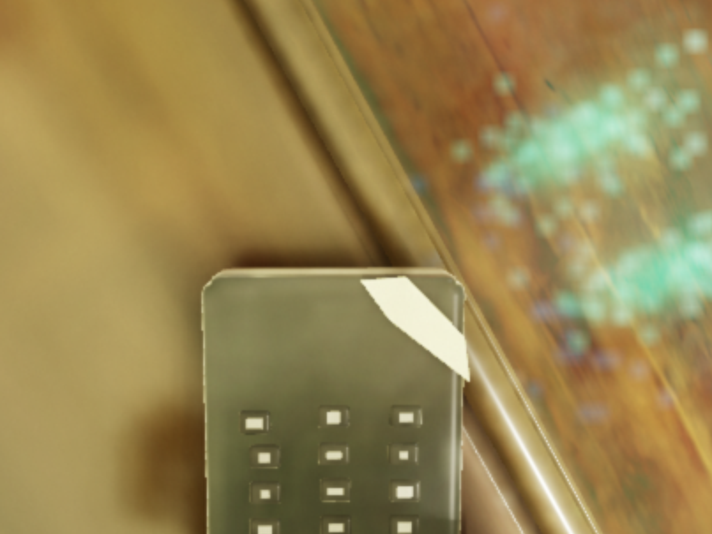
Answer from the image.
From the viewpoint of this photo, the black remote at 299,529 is 16.6 cm away.
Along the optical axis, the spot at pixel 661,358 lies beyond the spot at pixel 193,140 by 5.6 cm.
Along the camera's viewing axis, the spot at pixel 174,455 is 19.1 cm out.
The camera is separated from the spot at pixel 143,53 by 18.1 cm.
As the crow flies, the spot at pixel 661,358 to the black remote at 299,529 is 12.6 cm.
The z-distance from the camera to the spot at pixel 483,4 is 22.8 cm.
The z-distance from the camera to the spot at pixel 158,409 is 19.0 cm.
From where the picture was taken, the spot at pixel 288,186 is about 18.5 cm away.
